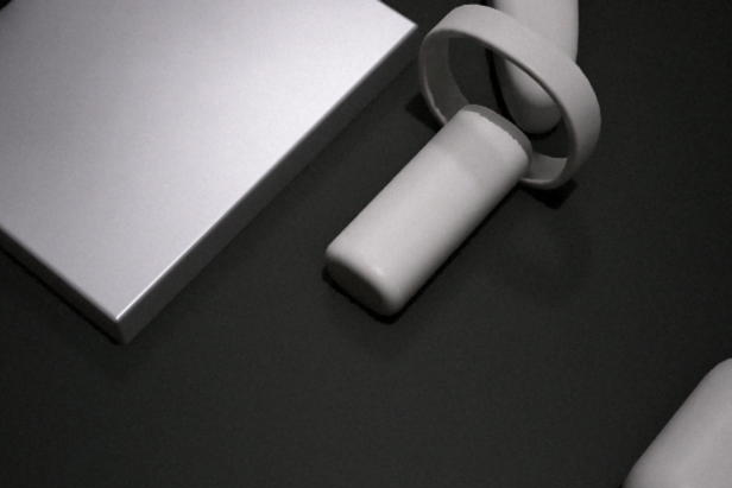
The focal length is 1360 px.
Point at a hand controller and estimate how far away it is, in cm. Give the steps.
Position in the image: (486, 171)
Edge pixels: (402, 307), (539, 33)
Size in pixels = √((539 − 402)² + (307 − 33)²) = 306 px
Real size ≈ 13.1 cm
Depth = focal length × real size / size in pixels = 1360 × 13.1 / 306 = 58.2 cm
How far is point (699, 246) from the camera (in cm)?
61.9
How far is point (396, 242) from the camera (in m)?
0.589
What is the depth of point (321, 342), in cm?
60.6
